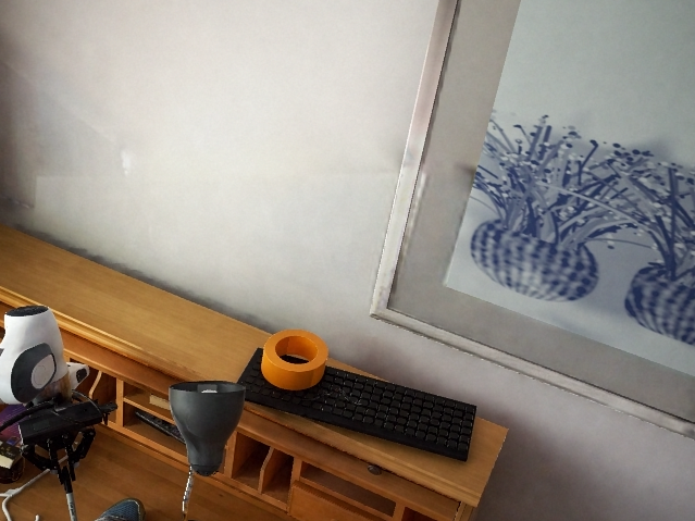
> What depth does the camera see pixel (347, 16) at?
1.31m
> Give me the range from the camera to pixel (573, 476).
1.50m
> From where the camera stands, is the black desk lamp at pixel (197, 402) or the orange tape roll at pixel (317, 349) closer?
the black desk lamp
